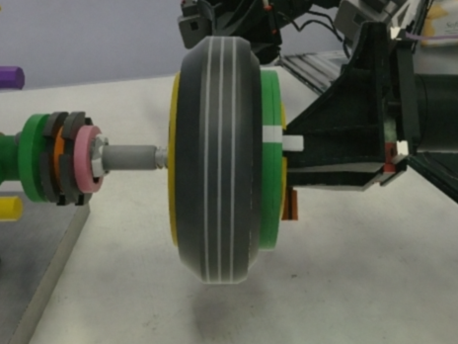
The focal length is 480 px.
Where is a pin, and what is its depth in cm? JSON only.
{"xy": [12, 206], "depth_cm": 27.5}
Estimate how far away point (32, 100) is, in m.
0.785
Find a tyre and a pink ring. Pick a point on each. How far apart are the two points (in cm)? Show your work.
Tyre: pixel (214, 110), depth ≈ 25.3 cm
Pink ring: pixel (84, 183), depth ≈ 31.8 cm
Difference across the image ≈ 10.1 cm
Depth difference = 31.8 - 25.3 = 6.5 cm
Distance = sqrt(difference across the image^2 + depth difference^2) = sqrt(10.1^2 + 6.5^2) = 12.0 cm
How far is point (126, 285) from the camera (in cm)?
41.5
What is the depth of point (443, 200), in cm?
54.1
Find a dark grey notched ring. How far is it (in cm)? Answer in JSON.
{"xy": [53, 127], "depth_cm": 31.1}
